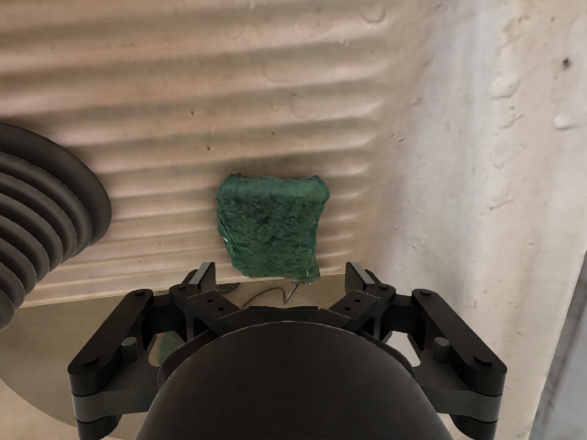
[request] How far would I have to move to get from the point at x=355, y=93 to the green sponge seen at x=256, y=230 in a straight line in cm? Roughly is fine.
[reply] 11
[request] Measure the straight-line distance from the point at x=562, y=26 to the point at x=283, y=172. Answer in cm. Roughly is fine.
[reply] 15
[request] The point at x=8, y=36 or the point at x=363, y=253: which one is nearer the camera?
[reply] point at x=8, y=36
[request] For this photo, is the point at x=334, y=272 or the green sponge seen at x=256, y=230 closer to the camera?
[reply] green sponge seen at x=256, y=230
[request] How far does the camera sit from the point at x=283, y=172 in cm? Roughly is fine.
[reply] 21
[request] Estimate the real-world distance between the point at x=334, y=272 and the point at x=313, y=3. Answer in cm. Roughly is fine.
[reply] 22
